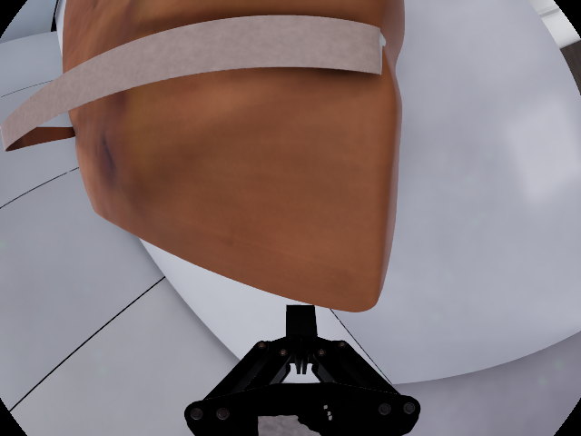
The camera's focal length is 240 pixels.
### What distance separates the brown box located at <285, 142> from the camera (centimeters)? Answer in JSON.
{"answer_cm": 6.1}

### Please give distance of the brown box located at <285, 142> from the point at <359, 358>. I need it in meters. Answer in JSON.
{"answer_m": 0.092}

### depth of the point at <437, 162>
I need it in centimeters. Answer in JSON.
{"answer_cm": 17.1}

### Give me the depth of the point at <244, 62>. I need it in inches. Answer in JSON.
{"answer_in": 1.5}

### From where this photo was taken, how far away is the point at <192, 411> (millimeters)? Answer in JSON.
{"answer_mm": 61}

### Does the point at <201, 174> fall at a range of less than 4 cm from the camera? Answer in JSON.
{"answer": false}

